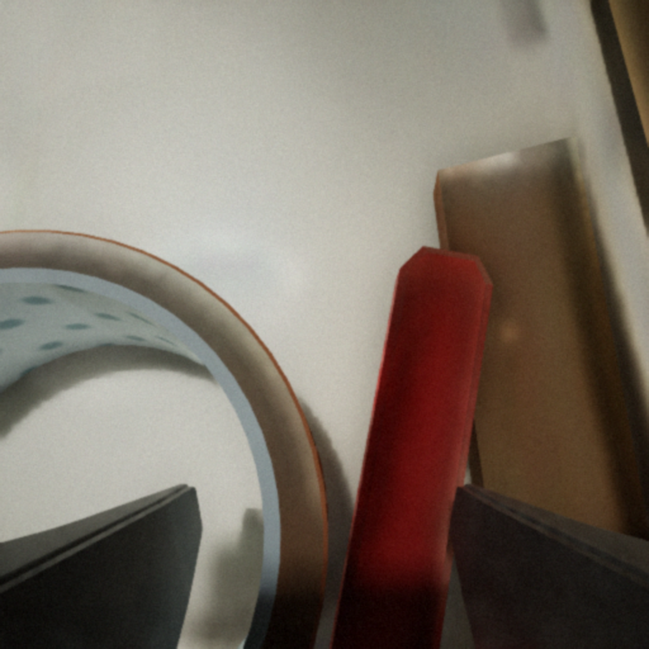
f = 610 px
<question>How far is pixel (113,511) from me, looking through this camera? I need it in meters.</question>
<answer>0.074</answer>
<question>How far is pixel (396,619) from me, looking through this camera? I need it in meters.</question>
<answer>0.118</answer>
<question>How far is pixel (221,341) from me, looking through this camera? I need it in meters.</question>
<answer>0.099</answer>
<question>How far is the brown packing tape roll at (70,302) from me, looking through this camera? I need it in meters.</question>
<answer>0.113</answer>
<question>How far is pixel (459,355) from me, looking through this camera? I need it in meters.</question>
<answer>0.129</answer>
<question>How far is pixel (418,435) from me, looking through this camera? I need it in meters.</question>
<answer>0.125</answer>
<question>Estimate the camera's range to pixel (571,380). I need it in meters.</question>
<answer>0.130</answer>
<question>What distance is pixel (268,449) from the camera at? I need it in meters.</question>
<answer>0.094</answer>
